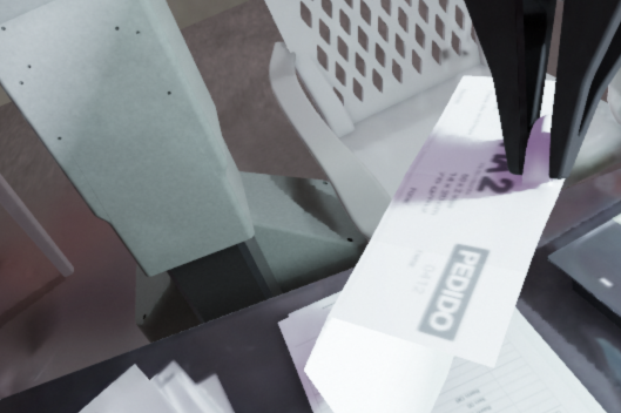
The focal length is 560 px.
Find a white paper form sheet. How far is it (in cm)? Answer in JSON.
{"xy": [426, 297], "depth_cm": 17.2}
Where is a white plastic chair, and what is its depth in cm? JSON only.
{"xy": [349, 153], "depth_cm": 96.5}
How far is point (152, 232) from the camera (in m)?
0.738
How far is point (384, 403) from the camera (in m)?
0.257
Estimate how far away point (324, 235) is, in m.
1.049
